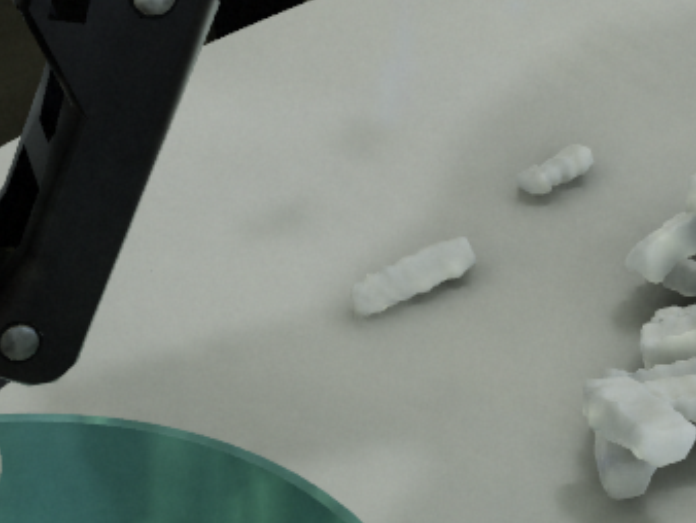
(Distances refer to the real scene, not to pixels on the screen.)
the spot at (x=561, y=491) / the spot at (x=349, y=130) distance - 6.3 inches
the spot at (x=561, y=491) range from camera - 17.7 inches
the spot at (x=338, y=515) depth value - 13.6 inches
